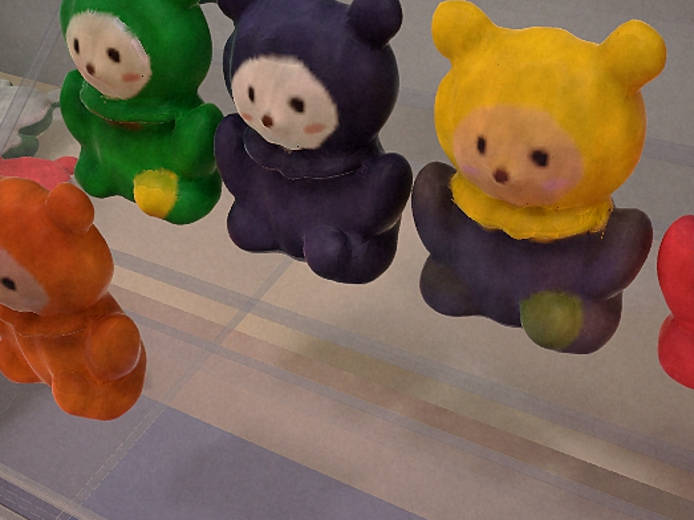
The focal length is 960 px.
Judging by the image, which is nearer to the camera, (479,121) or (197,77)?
(479,121)

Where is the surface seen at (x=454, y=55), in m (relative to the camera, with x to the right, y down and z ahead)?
(0.017, -0.033, 0.153)

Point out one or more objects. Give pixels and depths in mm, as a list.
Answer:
- dark purple bear (339,90): 162 mm
- yellow headed bear (556,118): 142 mm
- orange bear (15,247): 171 mm

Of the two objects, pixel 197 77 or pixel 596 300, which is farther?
pixel 197 77

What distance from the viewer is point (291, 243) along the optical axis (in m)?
0.19

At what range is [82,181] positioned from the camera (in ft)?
0.69

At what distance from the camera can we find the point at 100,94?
195mm

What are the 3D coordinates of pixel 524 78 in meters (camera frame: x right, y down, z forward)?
(0.026, -0.027, 0.144)

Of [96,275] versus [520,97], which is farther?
[96,275]

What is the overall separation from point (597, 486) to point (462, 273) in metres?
0.10

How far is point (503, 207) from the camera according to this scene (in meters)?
0.16

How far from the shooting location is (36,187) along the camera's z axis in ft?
0.57

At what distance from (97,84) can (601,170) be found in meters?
0.10

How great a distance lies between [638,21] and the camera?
0.14 metres

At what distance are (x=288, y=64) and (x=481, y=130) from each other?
1.43 inches

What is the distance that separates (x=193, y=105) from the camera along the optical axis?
0.637 feet

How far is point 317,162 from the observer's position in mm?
172

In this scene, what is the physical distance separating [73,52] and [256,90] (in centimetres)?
4.5
